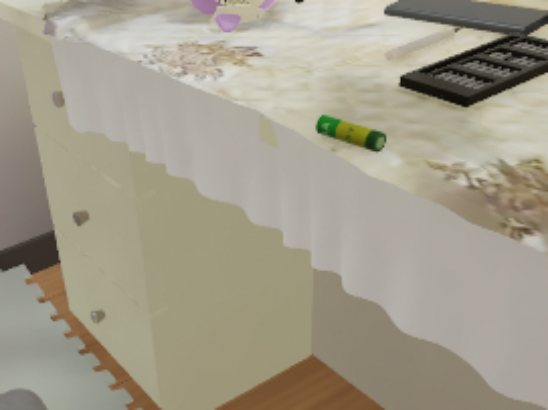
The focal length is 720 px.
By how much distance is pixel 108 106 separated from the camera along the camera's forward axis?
78.5 centimetres

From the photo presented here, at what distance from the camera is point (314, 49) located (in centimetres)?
70.1

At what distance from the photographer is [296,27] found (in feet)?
2.505

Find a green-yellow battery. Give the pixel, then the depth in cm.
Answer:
(344,130), 51.6 cm

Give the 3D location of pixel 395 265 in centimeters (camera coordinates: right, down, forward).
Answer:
(8.1, 4.2, 51.5)

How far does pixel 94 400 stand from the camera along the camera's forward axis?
1.203m

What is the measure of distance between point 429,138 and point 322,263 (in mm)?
128

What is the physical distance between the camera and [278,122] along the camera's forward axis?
559 millimetres

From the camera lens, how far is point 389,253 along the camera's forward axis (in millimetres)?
517

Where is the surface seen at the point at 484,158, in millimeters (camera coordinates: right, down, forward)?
(133, -29, 500)

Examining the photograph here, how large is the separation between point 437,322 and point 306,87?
22.4cm

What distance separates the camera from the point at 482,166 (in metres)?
0.490

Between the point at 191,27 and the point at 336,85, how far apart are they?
0.233 meters

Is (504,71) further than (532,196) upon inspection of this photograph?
Yes

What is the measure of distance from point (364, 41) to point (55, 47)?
1.147ft

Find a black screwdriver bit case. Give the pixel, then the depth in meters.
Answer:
(423,81), 0.596 meters

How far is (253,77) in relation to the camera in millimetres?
641
